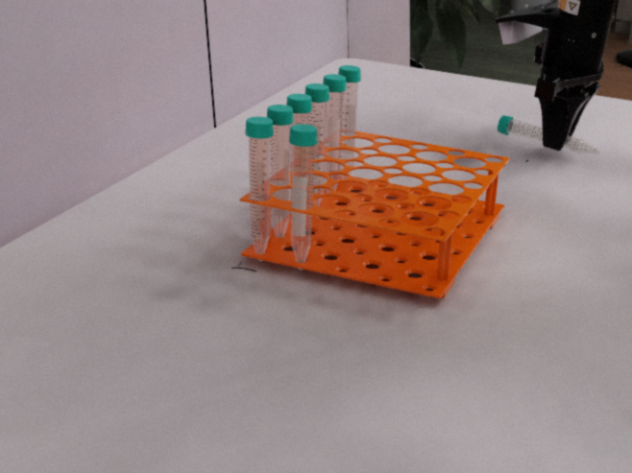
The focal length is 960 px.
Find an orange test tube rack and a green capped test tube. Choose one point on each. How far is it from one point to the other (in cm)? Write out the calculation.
Orange test tube rack: pixel (437, 270), depth ≈ 75.2 cm
Green capped test tube: pixel (305, 164), depth ≈ 72.3 cm
Difference across the image ≈ 12.8 cm
Depth difference = 75.2 - 72.3 = 2.9 cm
Total distance = √(difference across the image² + depth difference²) = √(12.8² + 2.9²) = 13.1 cm
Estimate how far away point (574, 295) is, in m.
0.767
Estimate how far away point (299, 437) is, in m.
0.573
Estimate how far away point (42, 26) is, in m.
0.797
